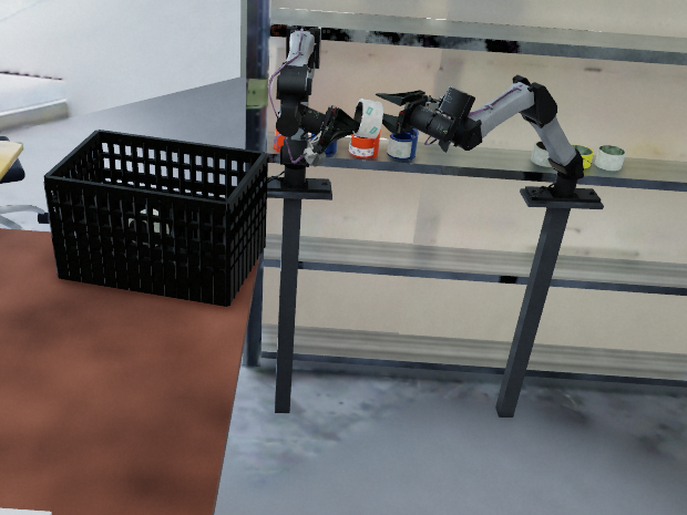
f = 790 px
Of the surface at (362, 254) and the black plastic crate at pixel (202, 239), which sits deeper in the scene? The surface at (362, 254) is the farther one.
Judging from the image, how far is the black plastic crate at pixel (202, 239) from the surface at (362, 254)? Roughly 1.08 metres in a straight line.
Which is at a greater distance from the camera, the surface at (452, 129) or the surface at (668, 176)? Farther: the surface at (668, 176)
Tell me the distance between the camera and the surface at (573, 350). Depth: 3.07 metres.
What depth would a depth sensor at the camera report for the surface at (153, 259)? About 1.82 metres.
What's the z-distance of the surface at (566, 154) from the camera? Looks like 2.26 metres.
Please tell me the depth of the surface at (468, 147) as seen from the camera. About 2.01 metres.
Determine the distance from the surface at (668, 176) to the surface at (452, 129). Straight line: 0.99 metres.
